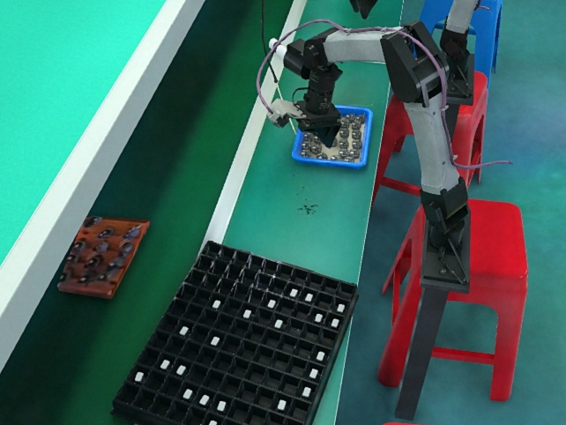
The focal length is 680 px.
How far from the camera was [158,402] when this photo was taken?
1.176 m

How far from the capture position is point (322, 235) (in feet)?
4.825

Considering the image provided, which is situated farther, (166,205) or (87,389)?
(166,205)

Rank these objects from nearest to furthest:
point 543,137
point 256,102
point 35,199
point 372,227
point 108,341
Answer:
point 35,199, point 108,341, point 256,102, point 372,227, point 543,137

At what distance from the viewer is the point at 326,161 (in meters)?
1.591

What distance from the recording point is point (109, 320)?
134.0 cm

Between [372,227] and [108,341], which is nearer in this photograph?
[108,341]

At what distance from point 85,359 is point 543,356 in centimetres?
143.8

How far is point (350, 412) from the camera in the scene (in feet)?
6.482

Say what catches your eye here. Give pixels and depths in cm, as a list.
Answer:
- flat orange-red block (88, 263): 141.9 cm

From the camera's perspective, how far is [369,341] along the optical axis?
7.018 ft

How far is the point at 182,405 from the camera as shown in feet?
3.808

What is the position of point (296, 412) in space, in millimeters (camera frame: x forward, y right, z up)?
(1175, 23, -344)

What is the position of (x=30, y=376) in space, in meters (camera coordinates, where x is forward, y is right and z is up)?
(1.256, -0.466, -0.302)

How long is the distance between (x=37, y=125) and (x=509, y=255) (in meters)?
1.248

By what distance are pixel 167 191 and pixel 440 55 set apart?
2.280 feet

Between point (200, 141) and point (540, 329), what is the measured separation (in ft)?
4.097

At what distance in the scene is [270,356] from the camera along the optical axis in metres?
1.245
